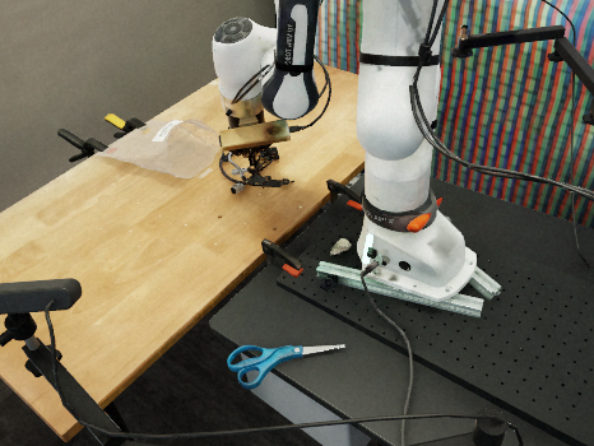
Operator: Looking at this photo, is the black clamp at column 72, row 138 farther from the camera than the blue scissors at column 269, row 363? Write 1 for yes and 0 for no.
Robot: 1
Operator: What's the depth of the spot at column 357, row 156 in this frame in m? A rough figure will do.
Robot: 1.4 m.
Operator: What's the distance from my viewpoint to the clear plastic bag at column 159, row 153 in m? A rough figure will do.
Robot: 1.3 m.
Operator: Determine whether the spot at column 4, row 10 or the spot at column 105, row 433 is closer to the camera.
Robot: The spot at column 105, row 433.
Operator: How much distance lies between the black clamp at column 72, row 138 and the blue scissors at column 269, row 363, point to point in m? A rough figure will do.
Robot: 0.9 m.
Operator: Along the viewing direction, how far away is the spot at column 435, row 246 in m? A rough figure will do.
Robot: 1.0 m.
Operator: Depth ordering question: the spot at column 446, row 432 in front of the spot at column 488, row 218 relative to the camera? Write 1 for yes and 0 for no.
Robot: 1
